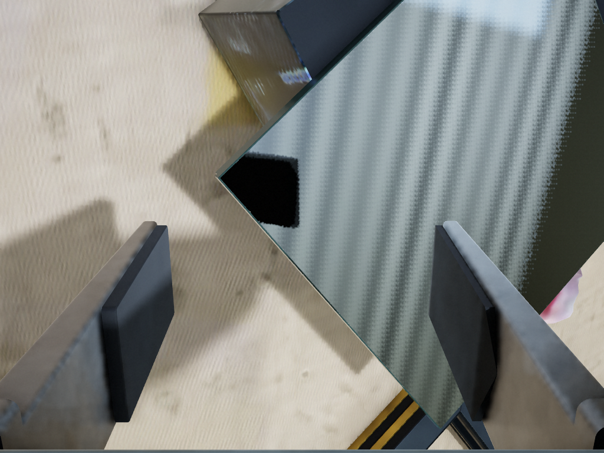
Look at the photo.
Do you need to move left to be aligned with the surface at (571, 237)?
no
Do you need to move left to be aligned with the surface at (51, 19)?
yes
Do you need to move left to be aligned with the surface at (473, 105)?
no
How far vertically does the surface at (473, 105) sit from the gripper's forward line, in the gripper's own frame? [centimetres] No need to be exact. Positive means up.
+4
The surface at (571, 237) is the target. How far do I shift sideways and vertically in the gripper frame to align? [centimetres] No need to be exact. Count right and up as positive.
[+12, -3]
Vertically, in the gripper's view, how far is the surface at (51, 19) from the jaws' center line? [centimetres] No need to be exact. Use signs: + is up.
+7
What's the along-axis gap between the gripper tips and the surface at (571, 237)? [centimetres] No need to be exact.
10
